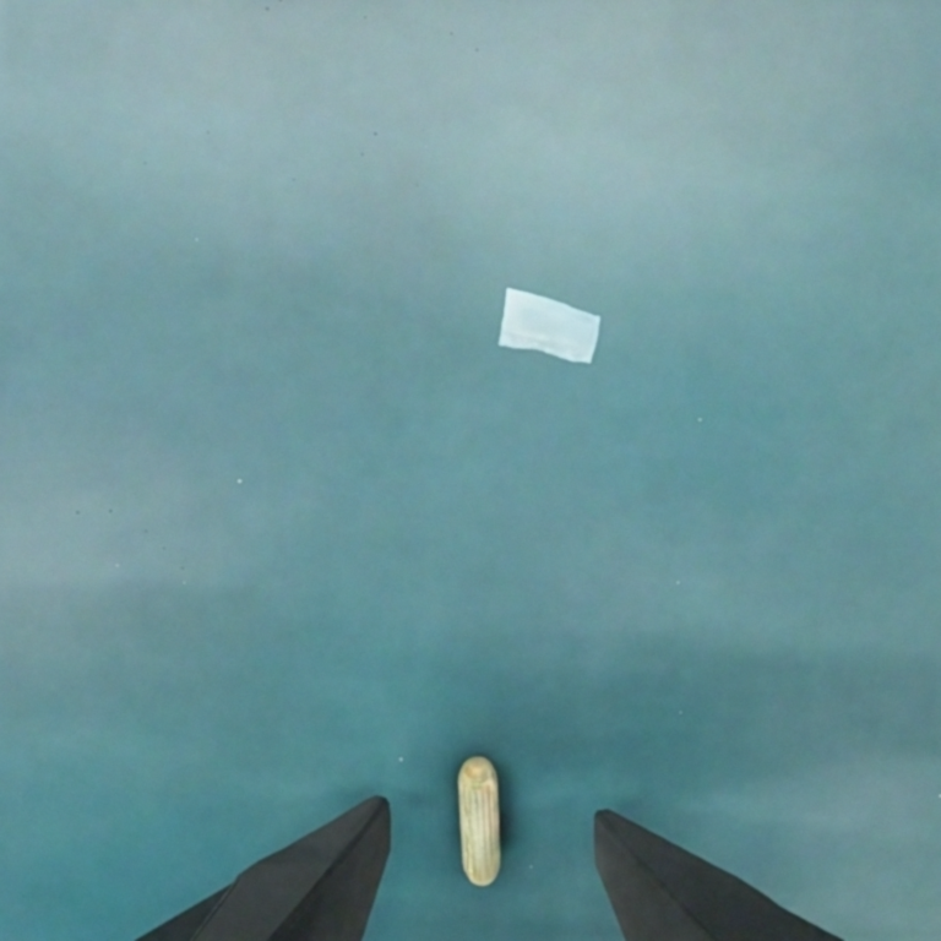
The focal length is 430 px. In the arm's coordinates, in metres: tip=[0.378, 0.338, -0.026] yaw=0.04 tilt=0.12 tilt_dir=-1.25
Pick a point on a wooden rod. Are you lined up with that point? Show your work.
Wooden rod: at (483, 820)
Going straight down, the gripper lands at: (489, 803)
Gap right in the image ≈ -0.001 m
Gap up in the image ≈ -0.003 m
Image right, in the arm's axes = (cos(yaw), sin(yaw)) = (cos(0.04), sin(0.04)) = (0.999, 0.040)
Image up, in the arm's axes = (-sin(yaw), cos(yaw)) = (-0.040, 0.999)
Move = gap right * image right + gap up * image up = -0.001 * (0.999, 0.040) + (-0.003) * (-0.040, 0.999) = (-0.001, -0.003) m
Goal = tip + move = (0.378, 0.338) + (-0.001, -0.003) = (0.377, 0.335) m
Distance to move = sqrt((-0.001)^2 + (-0.003)^2) = 0.003 m
Lined up (within 0.02 m)? 0.003 < 0.02, so yes
